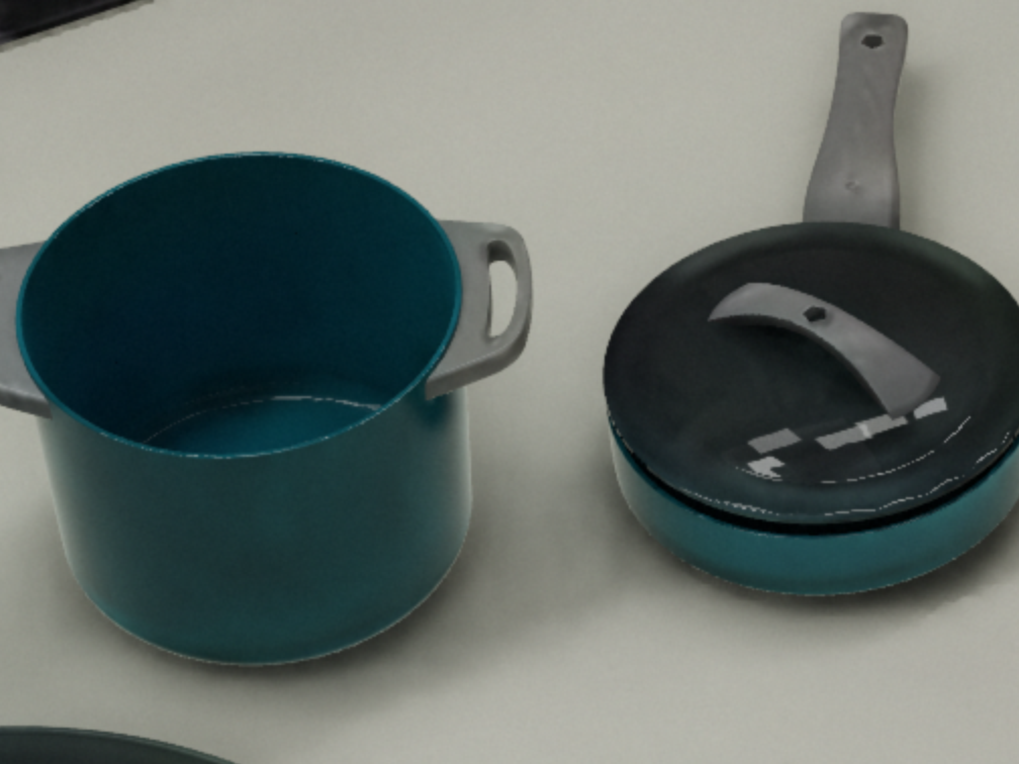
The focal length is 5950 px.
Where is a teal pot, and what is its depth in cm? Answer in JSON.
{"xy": [328, 383], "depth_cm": 158.8}
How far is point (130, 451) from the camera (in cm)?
146.7
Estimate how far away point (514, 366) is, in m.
1.597
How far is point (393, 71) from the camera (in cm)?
168.4
